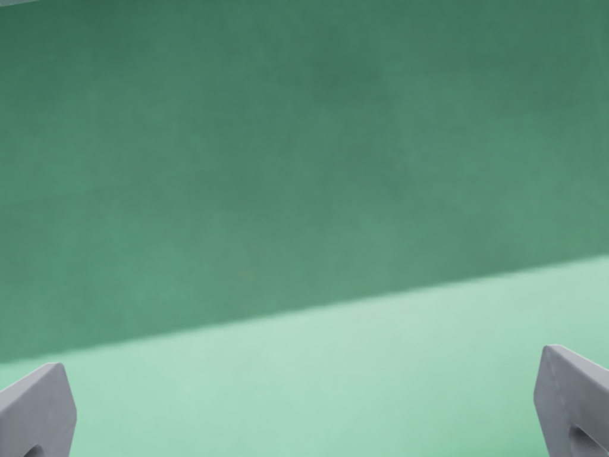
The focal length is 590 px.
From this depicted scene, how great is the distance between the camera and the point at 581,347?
0.874 m

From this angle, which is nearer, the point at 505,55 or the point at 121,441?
the point at 121,441

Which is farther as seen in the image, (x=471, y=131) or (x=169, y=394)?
(x=471, y=131)

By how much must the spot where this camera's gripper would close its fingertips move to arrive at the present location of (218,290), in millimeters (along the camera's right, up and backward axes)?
(-128, -64, -772)

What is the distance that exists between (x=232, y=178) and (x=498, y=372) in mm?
490

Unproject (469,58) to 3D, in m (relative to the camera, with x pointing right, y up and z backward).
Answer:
(0.261, 0.268, -0.940)

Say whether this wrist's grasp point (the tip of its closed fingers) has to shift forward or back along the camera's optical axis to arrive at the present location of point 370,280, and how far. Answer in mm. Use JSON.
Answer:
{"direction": "forward", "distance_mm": 774}

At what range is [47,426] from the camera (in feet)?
0.338

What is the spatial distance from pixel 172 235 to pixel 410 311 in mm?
374

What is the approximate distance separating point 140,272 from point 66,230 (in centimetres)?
13.0

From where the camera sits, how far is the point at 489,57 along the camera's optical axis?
94.1 cm

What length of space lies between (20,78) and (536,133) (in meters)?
0.812

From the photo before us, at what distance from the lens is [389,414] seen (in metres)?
0.860

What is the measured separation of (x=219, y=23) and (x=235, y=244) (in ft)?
1.171

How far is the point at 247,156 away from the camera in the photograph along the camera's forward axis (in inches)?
36.10

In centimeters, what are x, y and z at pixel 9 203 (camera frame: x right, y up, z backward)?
(-45.0, 3.8, -90.6)

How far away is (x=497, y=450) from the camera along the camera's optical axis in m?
0.852

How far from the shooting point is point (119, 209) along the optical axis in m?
0.905

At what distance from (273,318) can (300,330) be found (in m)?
0.042

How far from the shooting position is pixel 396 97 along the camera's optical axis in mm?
931

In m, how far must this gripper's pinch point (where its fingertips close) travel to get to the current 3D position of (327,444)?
0.792

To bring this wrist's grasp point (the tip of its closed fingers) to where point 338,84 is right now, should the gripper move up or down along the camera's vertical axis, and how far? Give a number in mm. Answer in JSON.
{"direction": "up", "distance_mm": 255}

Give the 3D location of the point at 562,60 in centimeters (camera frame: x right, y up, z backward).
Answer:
(40.7, 26.5, -94.0)

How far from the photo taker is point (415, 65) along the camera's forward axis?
3.079 ft
